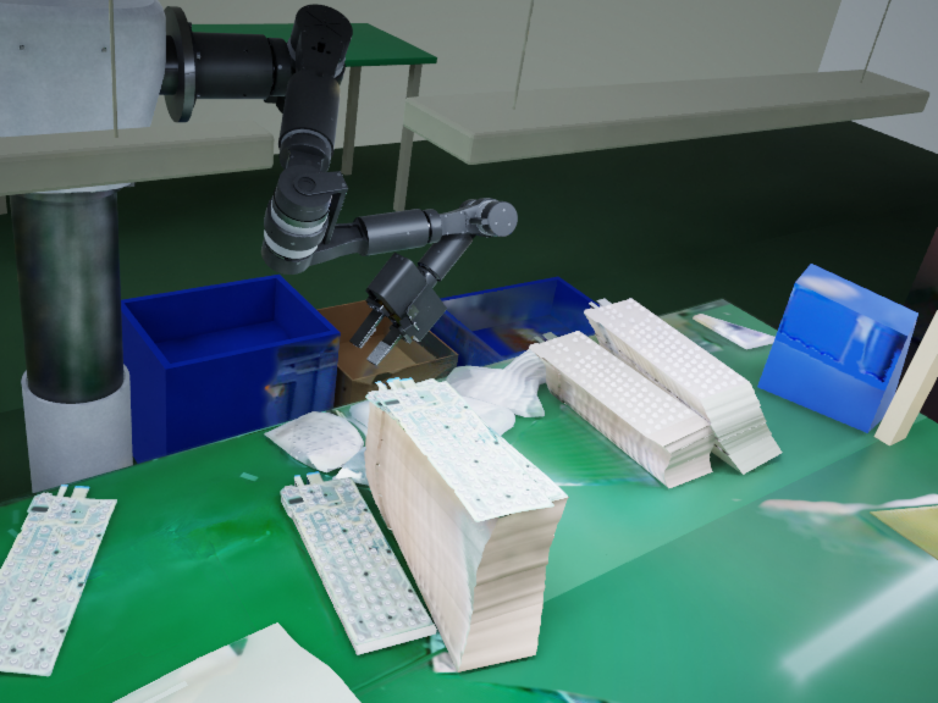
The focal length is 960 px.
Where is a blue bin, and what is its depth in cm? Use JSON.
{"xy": [859, 356], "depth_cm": 200.8}
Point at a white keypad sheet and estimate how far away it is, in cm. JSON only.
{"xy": [437, 420], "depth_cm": 146.0}
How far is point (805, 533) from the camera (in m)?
1.733
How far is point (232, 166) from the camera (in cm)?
76.7
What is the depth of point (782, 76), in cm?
126.6
